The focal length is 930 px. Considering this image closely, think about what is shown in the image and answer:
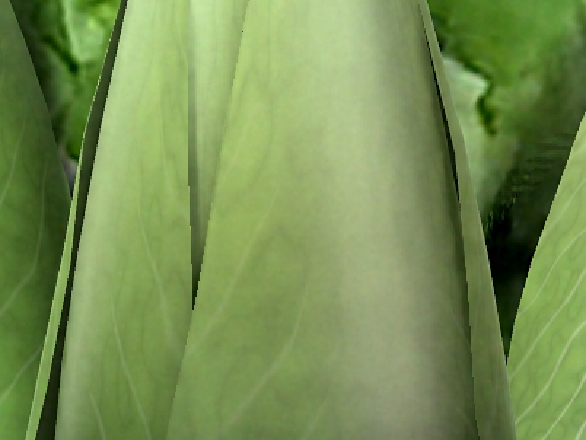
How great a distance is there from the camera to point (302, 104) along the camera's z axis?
0.371ft

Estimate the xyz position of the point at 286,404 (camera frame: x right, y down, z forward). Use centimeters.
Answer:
(-0.1, 2.3, 11.5)

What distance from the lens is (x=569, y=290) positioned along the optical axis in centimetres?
22.8

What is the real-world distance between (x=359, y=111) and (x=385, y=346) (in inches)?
1.16

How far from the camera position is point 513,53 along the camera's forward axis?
227 millimetres

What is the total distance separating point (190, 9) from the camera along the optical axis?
11.6 centimetres

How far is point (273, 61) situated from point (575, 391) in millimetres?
158

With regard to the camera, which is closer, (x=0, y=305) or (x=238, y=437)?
(x=238, y=437)

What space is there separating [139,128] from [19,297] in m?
0.090

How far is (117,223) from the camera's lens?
0.123m

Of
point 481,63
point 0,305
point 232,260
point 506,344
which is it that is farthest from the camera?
point 506,344

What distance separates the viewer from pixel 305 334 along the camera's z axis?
115 millimetres

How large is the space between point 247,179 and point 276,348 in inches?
0.83

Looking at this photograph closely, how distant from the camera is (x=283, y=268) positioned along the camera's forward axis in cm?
11.4

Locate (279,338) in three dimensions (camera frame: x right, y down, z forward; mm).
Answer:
(-2, 15, 114)

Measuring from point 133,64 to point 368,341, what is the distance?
4.7 cm

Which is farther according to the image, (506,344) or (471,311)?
(506,344)

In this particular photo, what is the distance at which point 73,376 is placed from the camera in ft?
0.427

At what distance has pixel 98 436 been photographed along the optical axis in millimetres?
127

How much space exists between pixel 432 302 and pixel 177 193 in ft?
0.117

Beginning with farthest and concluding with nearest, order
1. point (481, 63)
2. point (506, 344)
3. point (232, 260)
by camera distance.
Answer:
point (506, 344) > point (481, 63) > point (232, 260)

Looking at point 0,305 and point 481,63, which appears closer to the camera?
point 0,305

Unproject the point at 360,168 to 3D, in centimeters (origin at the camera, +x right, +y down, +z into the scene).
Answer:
(0.8, -0.6, 11.4)
